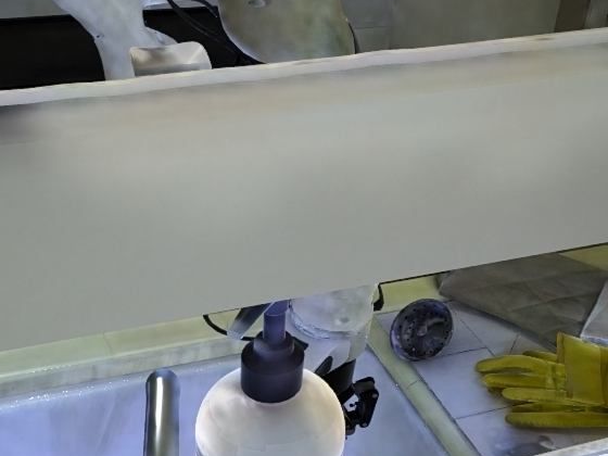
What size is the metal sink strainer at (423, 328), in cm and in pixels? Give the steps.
Real size ≈ 8.6 cm
Edges: (390, 345), (451, 315)
Size in pixels = √((451 - 390)² + (345 - 315)²) = 68 px
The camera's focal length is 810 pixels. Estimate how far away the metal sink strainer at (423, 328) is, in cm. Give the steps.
Depth = focal length · real size / size in pixels = 810 · 8.6 / 68 = 102.4 cm
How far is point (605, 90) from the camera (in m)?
0.24
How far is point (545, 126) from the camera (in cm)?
24.6
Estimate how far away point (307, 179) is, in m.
0.23
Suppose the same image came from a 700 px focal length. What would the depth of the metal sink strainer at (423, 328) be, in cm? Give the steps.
Depth = focal length · real size / size in pixels = 700 · 8.6 / 68 = 88.5 cm
